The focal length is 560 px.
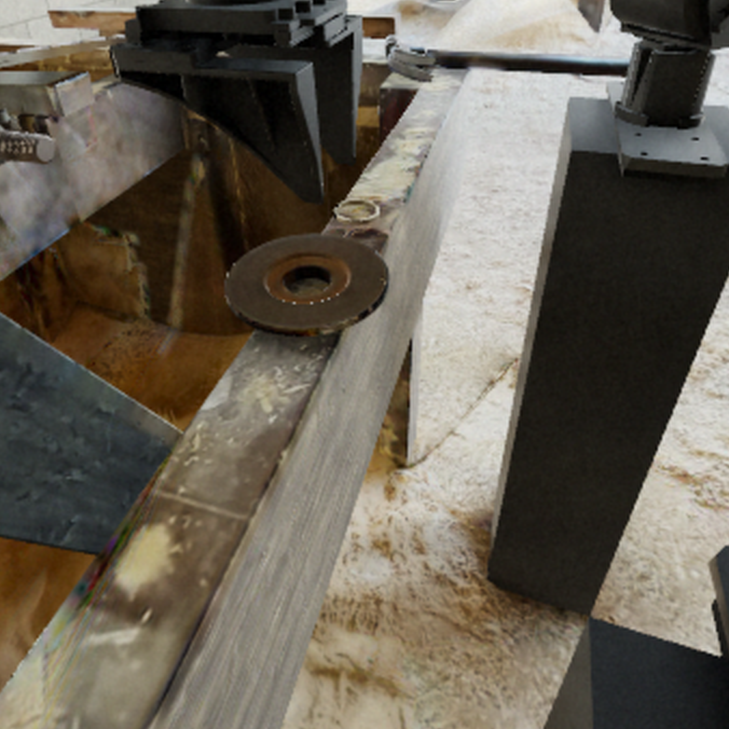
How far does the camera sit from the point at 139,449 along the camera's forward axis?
208 millimetres

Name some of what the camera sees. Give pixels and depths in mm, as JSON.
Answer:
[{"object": "dark flange", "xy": [322, 259], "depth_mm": 304}]

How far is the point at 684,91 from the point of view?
0.415 metres

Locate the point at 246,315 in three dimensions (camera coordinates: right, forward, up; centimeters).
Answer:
(-5.6, 26.8, 2.7)

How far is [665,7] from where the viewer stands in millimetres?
364

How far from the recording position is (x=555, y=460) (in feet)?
2.261

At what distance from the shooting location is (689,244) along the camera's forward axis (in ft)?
1.520

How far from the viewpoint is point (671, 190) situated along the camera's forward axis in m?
0.435

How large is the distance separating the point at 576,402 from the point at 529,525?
0.230m

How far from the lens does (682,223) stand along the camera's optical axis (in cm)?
45.2

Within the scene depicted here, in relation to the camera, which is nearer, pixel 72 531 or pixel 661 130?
pixel 72 531

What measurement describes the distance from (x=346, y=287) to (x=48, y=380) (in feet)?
0.507

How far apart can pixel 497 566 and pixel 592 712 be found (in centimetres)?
72.7

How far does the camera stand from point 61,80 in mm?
490

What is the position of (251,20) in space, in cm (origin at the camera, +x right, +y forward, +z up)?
(-5.1, 22.7, 15.9)

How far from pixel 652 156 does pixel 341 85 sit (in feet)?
0.809

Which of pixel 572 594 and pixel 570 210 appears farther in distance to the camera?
pixel 572 594

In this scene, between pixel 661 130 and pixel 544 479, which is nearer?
pixel 661 130
